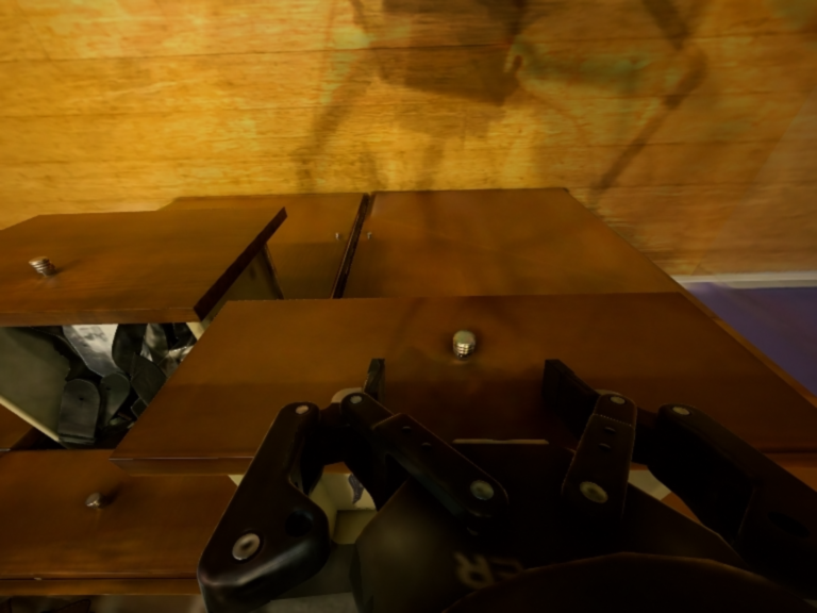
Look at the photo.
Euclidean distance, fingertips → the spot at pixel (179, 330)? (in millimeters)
368mm
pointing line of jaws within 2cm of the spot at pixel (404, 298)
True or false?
False
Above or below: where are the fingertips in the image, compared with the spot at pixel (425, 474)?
Above
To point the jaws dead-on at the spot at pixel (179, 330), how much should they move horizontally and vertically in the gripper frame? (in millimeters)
Left by 309mm, then down by 47mm
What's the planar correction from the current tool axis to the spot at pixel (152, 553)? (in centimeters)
Left by 28.3cm, then down by 23.9cm
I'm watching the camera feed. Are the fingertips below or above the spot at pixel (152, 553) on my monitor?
Above
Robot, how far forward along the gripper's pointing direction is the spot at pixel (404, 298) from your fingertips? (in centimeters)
7.1cm
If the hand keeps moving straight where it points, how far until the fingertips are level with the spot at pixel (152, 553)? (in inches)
2.9in
